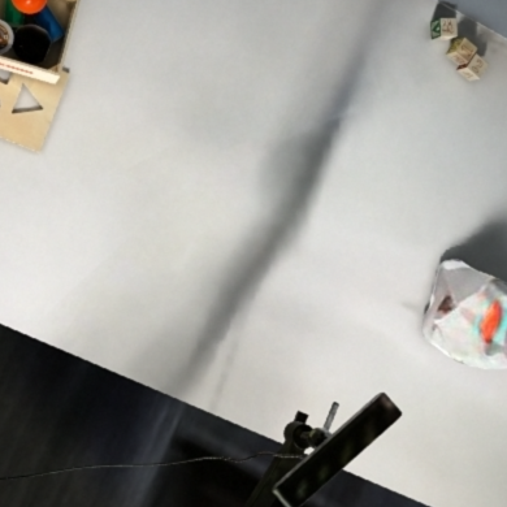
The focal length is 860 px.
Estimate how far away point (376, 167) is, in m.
1.398
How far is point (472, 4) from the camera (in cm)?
137.3
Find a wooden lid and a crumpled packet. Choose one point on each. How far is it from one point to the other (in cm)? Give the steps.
Wooden lid: at (27, 125), depth ≈ 128.0 cm
Crumpled packet: at (482, 337), depth ≈ 133.3 cm
Gap across the image ≈ 76.6 cm
Depth gap = 133.3 - 128.0 = 5.3 cm
Distance = √(gap across the image² + depth gap²) = √(76.6² + 5.3²) = 76.8 cm
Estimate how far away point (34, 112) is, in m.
1.282
